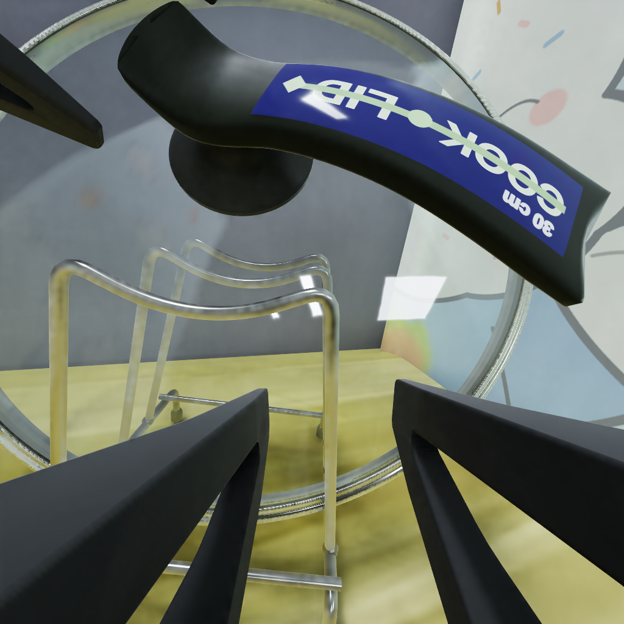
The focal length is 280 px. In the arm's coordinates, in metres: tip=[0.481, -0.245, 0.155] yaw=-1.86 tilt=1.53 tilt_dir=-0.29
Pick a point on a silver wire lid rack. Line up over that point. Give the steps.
Silver wire lid rack: at (122, 289)
Where the gripper would land: below the picture
Error right in the picture ≈ -0.063 m
Error up in the picture ≈ 0.012 m
Picture right, in the arm's axes = (cos(yaw), sin(yaw)) = (cos(-1.86), sin(-1.86)) = (-0.285, -0.958)
Picture up, in the arm's axes = (-sin(yaw), cos(yaw)) = (0.958, -0.285)
Move = error right · picture right + error up · picture up = -0.063 · (-0.285, -0.958) + 0.012 · (0.958, -0.285) = (0.029, 0.057) m
New position = tip + move = (0.481, -0.245) + (0.029, 0.057) = (0.510, -0.188) m
Length of the move = √(0.029² + 0.057²) = 0.064 m
Already lined up (within 0.02 m)? 0.064 ≥ 0.02, so no
